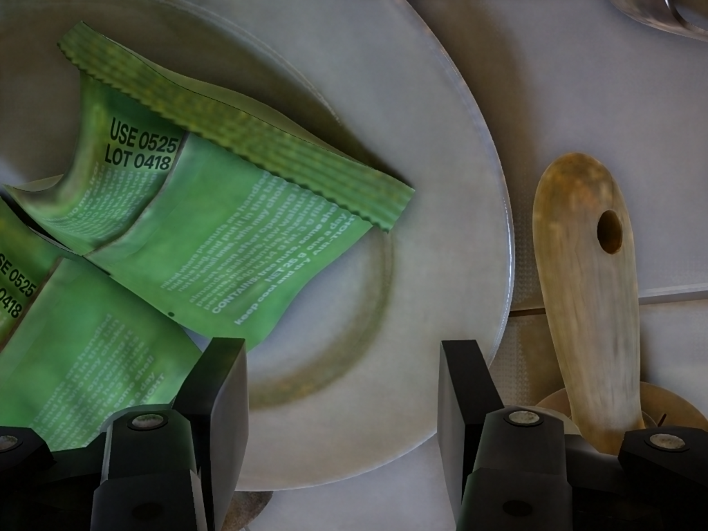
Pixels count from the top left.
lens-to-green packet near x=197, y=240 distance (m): 0.197
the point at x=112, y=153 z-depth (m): 0.167
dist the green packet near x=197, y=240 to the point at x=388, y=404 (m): 0.085
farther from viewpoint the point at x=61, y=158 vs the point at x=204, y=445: point at x=61, y=158
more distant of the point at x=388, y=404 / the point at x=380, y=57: point at x=388, y=404
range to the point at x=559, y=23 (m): 0.184
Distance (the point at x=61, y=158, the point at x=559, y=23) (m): 0.144
